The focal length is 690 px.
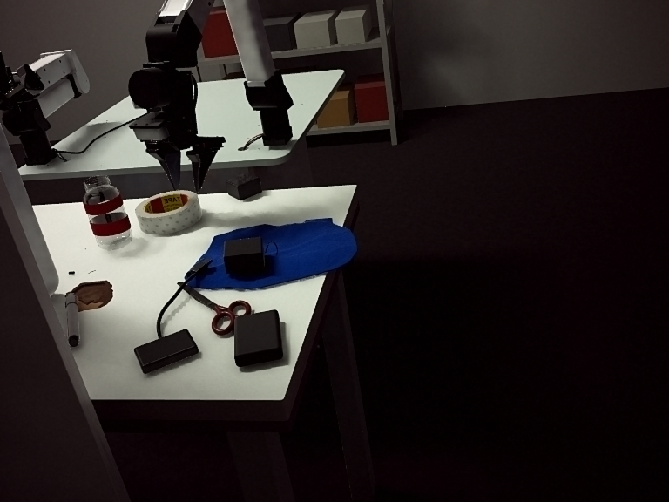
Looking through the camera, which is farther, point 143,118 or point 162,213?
point 162,213

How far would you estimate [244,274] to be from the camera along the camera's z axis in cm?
102.5

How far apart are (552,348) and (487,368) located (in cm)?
20.5

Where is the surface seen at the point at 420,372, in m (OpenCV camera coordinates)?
(0.244, 0.345, 1.960)

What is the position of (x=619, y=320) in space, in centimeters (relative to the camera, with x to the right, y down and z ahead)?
(84.3, 20.5, 204.1)

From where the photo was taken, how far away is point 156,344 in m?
0.89

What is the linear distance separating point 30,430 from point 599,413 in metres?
1.37

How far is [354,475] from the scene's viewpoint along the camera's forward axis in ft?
5.08

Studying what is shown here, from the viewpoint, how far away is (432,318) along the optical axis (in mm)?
2185

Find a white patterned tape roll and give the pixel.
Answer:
(167, 216)

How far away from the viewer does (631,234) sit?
246.6cm

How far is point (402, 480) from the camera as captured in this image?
1.62 m

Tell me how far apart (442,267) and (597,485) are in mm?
1051

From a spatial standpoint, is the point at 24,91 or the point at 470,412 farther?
the point at 470,412

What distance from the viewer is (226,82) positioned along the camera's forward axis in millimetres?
2134

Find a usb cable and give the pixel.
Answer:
(200, 265)

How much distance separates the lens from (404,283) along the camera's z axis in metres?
2.39

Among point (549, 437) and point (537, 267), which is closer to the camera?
point (549, 437)

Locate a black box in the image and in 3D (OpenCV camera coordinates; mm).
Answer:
(239,187), at (-178, -118, 1287)

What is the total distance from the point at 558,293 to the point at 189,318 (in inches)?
61.14

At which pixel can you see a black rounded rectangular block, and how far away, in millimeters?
(251, 349), 837 millimeters

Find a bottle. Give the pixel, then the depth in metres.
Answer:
(117, 233), 1.171 metres
